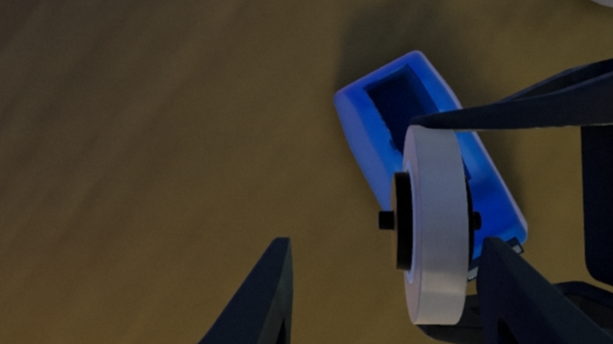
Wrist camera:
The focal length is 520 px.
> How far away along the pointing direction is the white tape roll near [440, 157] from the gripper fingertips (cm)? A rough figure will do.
2 cm
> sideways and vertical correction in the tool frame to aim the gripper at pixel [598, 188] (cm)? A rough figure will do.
8 cm right, 3 cm down
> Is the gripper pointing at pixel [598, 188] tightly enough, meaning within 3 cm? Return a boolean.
false
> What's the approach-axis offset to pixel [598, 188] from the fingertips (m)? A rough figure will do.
0.06 m
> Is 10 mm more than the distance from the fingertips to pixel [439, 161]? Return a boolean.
false
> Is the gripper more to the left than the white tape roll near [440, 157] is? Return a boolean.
true
